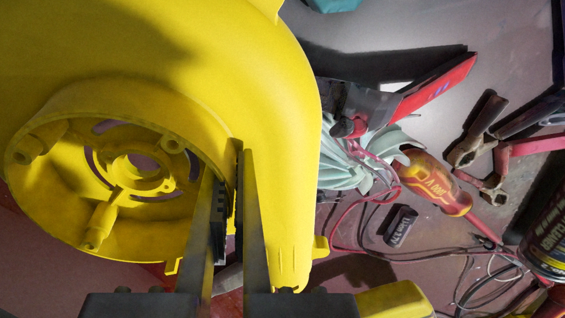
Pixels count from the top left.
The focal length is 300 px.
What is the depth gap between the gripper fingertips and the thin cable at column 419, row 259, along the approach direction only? Estimated 10.3 centimeters.
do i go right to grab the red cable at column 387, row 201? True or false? True
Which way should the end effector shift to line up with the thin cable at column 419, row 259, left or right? Right, judging by the image.
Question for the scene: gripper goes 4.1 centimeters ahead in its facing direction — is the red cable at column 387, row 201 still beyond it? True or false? True
